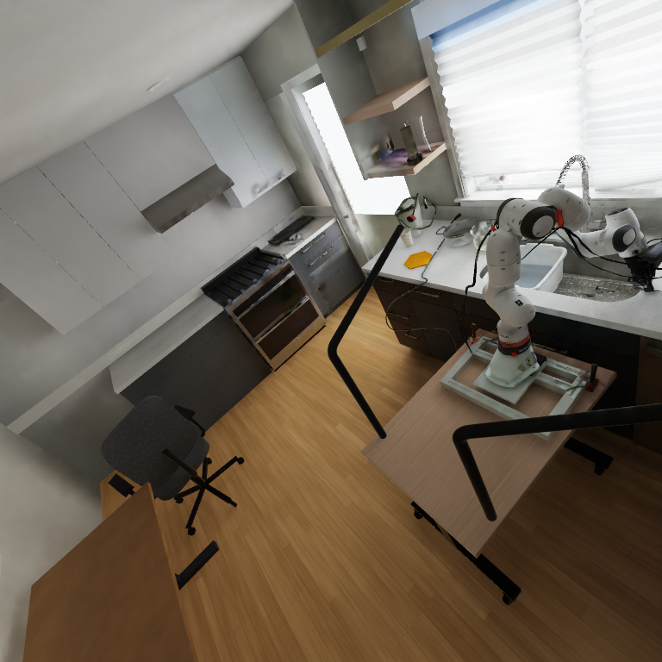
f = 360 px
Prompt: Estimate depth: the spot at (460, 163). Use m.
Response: 2.19

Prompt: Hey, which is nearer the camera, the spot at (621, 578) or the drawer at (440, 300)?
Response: spot at (621, 578)

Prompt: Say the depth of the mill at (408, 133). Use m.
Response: 1.98

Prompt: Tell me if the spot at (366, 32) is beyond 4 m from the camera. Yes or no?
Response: No

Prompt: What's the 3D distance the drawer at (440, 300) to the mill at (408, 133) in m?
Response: 0.96

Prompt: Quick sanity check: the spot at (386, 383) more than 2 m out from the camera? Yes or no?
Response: Yes

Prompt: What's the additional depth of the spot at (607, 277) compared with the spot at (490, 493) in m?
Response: 0.51

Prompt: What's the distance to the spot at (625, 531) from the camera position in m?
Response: 1.62

